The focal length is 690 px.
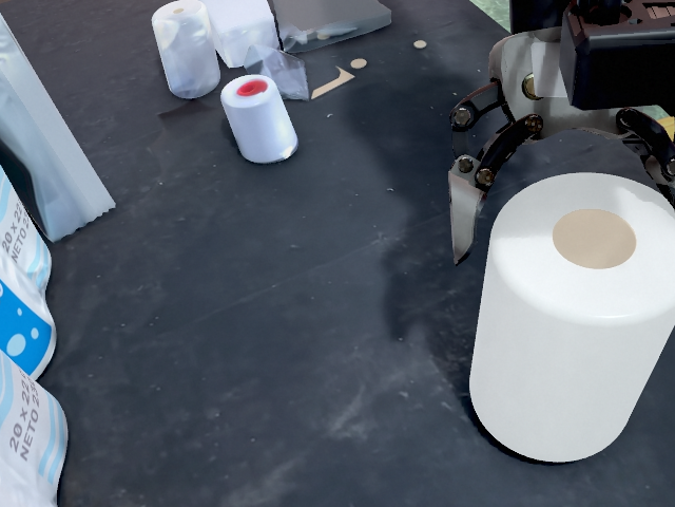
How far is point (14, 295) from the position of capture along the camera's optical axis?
0.50 meters

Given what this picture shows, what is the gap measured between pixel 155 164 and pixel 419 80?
0.28 meters

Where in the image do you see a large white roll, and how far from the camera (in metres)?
[576,353], 0.326 metres

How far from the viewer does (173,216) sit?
633 mm

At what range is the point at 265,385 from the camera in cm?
49.1

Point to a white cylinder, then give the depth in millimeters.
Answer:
[200, 62], 746 millimeters

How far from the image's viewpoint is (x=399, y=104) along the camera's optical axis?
70.1 centimetres

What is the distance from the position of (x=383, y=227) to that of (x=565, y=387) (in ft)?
0.86

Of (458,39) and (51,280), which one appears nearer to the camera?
(51,280)

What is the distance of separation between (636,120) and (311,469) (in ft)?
0.92

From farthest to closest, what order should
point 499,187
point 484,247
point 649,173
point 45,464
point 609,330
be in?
point 499,187
point 484,247
point 45,464
point 649,173
point 609,330

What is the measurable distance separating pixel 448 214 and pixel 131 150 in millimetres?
339

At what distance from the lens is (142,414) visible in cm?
49.0

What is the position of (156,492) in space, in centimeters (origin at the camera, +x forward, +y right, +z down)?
(44.7, -11.5, 15.2)

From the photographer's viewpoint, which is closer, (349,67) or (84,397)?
(84,397)

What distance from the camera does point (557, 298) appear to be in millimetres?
317

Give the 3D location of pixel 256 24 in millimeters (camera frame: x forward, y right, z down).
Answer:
(776, -90, -255)

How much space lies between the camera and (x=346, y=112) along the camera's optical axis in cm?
70.5

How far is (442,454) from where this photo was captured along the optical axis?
0.43 meters
